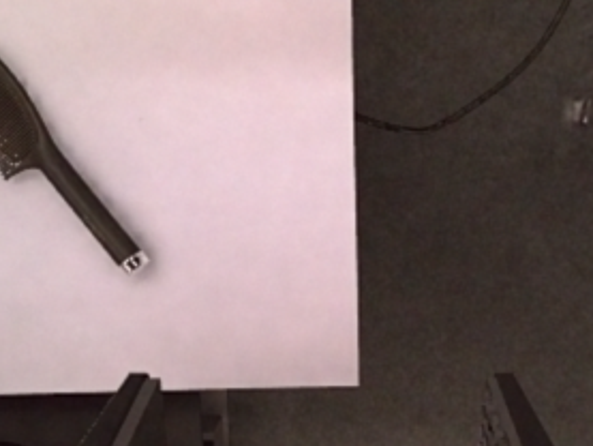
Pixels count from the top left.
Not the pixel distance, the real one: how far is the spot at (420, 367) from the spot at (463, 114)? Answer: 448 millimeters.
Can you tell me which is farther away, the spot at (561, 206) or the spot at (253, 241)? Answer: The spot at (561, 206).
What's the camera's distance to the spot at (420, 367)? Answer: 1117 millimeters.
How much depth separates the spot at (300, 213) from the spot at (463, 114)? Answer: 577 millimeters.
Next, the distance between the spot at (253, 241) and the spot at (300, 213). Answer: 40 millimeters.
